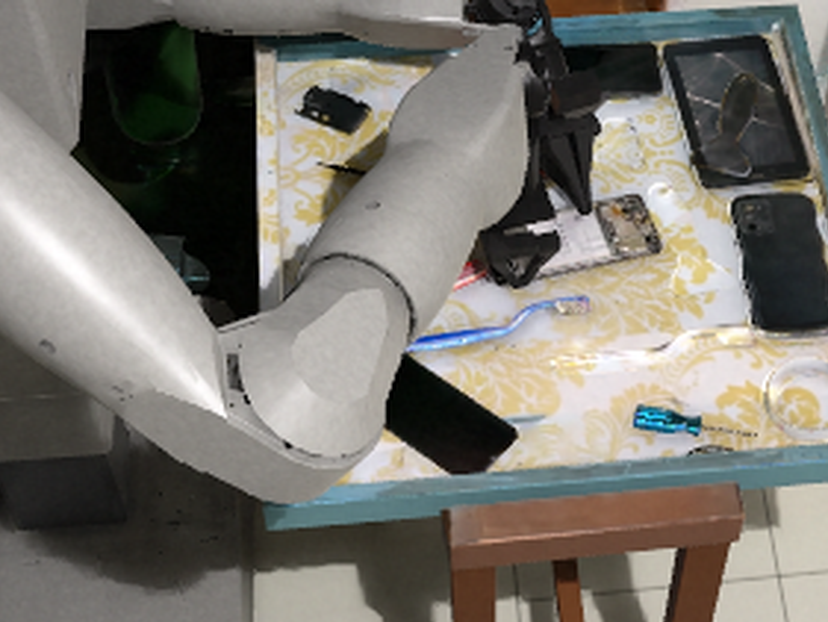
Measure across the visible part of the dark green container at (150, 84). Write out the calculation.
Real size ≈ 10.8 cm
Edge pixels: (109, 90), (200, 77)
Size in the image = √((200 - 109)² + (90 - 77)²) = 92 px
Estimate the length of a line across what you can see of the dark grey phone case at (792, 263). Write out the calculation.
Real size ≈ 8.1 cm
Edge pixels: (743, 273), (824, 258)
Size in the image = √((824 - 743)² + (273 - 258)²) = 82 px
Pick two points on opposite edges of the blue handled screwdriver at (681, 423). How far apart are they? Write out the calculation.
Real size ≈ 11.0 cm
Edge pixels: (633, 415), (756, 436)
Size in the image = √((756 - 633)² + (436 - 415)²) = 125 px
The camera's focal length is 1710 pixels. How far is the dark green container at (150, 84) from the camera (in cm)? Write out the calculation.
Distance from the camera = focal length · real size / size in the image = 1710 · 10.8 / 92 = 200.7 cm
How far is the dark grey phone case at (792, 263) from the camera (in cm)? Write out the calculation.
Distance from the camera = focal length · real size / size in the image = 1710 · 8.1 / 82 = 168.9 cm
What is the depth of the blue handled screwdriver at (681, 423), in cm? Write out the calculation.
Distance from the camera = focal length · real size / size in the image = 1710 · 11.0 / 125 = 150.5 cm
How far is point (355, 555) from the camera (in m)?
1.99
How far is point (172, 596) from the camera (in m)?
1.85
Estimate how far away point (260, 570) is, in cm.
197.6
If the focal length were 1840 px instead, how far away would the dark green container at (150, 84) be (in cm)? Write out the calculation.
Distance from the camera = focal length · real size / size in the image = 1840 · 10.8 / 92 = 216.0 cm
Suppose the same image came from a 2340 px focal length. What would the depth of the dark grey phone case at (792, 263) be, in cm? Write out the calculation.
Distance from the camera = focal length · real size / size in the image = 2340 · 8.1 / 82 = 231.1 cm
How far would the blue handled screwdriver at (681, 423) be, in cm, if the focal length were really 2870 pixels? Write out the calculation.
Distance from the camera = focal length · real size / size in the image = 2870 · 11.0 / 125 = 252.6 cm
